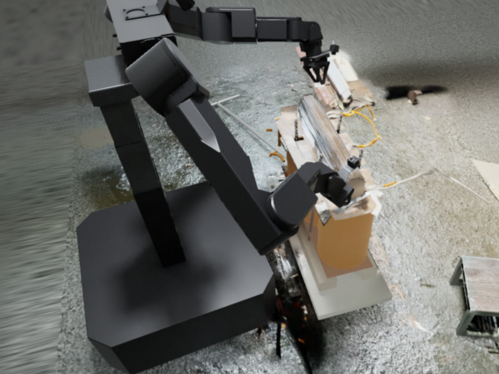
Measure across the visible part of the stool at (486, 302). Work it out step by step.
Real size ≈ 29.4 cm
Endpoints: (481, 257), (490, 338)
Apparent size = √((490 − 481)² + (338 − 257)²) = 81 px
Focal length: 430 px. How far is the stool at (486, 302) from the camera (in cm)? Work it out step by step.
Distance from the camera = focal length × real size ÷ apparent size = 430 × 29.4 ÷ 81 = 156.1 cm
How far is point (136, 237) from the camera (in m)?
1.557
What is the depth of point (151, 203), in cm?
125.3
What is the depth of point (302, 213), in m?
0.874
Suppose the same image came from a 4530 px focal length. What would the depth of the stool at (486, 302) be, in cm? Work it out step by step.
Distance from the camera = focal length × real size ÷ apparent size = 4530 × 29.4 ÷ 81 = 1644.2 cm
